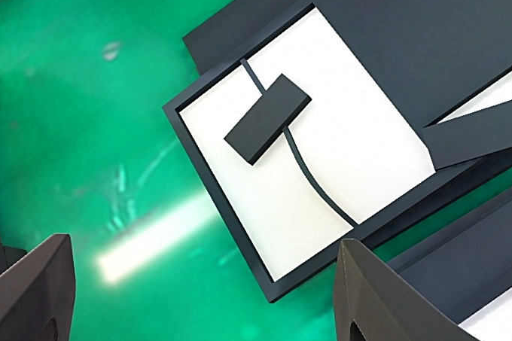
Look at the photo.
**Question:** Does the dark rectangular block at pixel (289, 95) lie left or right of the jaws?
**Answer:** right

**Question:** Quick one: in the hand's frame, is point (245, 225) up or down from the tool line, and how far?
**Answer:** 75 mm down

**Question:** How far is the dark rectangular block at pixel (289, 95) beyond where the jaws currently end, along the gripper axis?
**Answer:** approx. 129 mm

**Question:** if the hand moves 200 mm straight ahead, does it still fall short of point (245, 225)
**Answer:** nope

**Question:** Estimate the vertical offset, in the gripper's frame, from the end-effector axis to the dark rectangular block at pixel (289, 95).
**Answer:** 33 mm down

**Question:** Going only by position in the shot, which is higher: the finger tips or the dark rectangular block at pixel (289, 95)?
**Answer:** the dark rectangular block at pixel (289, 95)

